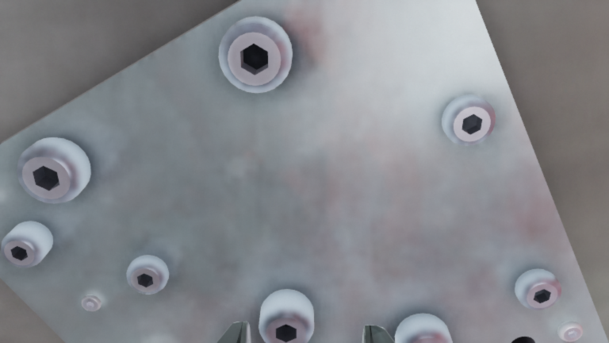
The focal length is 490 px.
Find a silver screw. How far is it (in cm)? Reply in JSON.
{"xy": [291, 315], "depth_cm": 10.3}
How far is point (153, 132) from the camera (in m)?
0.095
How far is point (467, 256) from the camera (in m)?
0.107
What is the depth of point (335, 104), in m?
0.092
